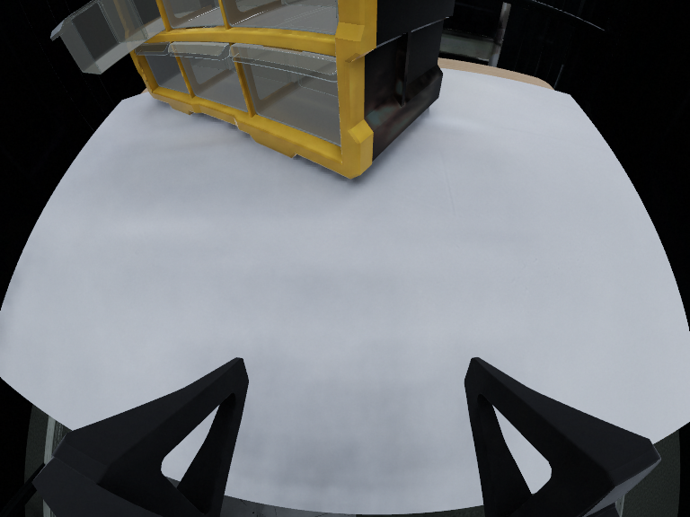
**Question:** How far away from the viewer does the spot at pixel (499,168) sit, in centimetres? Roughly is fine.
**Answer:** 25 centimetres

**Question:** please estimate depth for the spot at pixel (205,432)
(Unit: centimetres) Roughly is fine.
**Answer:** 15 centimetres

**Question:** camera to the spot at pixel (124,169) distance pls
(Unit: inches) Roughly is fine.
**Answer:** 11 inches

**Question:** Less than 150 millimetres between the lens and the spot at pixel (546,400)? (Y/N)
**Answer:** Y

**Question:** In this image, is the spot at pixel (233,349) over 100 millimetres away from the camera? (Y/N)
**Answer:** Y

